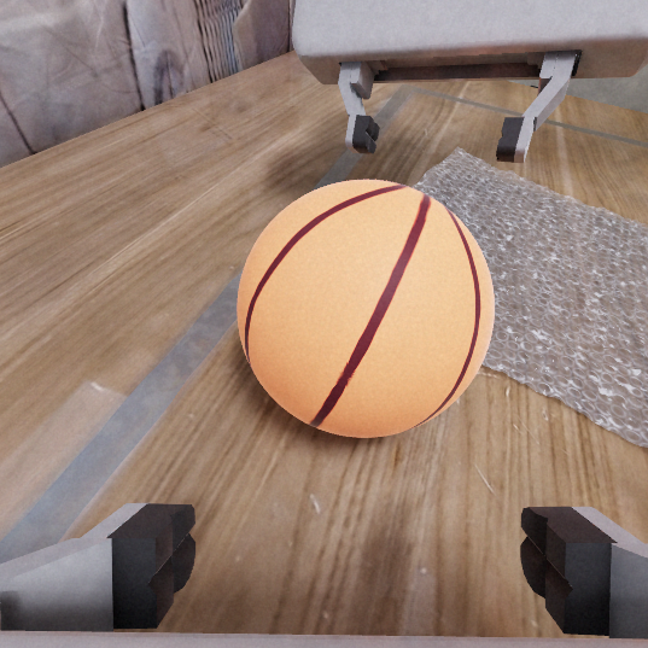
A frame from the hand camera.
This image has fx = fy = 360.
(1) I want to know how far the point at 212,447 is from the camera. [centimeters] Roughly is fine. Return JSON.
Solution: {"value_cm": 18}
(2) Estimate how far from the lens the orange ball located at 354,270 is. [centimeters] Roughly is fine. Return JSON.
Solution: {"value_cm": 12}
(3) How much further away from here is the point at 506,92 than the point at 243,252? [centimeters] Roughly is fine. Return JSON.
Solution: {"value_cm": 42}
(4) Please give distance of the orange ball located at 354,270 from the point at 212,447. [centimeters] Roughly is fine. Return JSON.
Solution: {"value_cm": 12}
